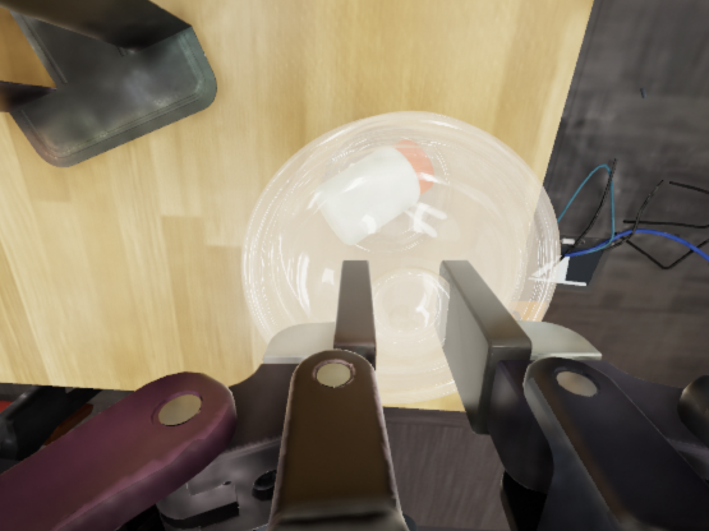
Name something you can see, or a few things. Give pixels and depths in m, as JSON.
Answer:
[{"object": "black bookend", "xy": [107, 91], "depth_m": 0.183}]

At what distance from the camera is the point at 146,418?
4.0 centimetres

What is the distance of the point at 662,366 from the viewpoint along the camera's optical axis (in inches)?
46.51

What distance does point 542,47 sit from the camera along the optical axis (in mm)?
173

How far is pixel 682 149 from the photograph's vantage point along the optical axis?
885mm

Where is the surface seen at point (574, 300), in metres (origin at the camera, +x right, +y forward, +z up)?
(0.698, 1.078, -0.107)

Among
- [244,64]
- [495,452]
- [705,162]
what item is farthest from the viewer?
[495,452]

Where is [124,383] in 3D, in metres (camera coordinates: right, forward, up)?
(-0.181, 0.272, -0.092)

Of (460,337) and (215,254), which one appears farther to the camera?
(215,254)

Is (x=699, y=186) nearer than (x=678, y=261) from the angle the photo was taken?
Yes

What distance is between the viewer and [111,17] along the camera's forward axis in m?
0.137

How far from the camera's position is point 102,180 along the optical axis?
0.673 ft

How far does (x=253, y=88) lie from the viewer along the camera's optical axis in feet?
0.600

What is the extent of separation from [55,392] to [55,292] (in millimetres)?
246

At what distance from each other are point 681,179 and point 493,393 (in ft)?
4.110

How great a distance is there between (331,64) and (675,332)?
4.800 ft

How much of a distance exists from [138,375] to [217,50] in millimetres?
240

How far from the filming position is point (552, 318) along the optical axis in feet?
3.631
